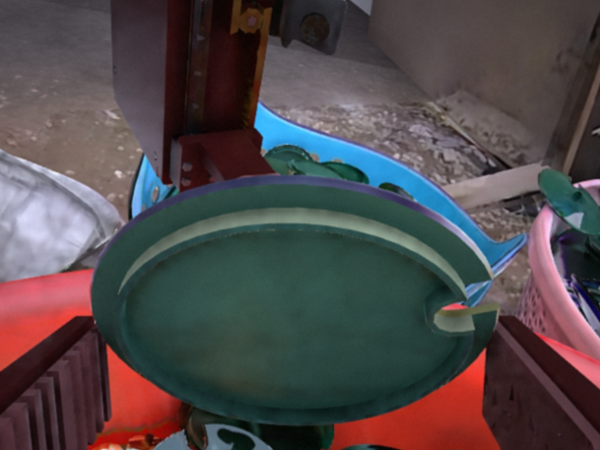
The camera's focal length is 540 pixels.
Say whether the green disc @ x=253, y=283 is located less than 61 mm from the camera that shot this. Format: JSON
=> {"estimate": false}
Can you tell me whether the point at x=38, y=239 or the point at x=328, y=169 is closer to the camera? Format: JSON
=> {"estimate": "point at x=328, y=169"}
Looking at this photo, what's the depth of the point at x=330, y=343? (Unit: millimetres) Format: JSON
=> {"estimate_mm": 111}
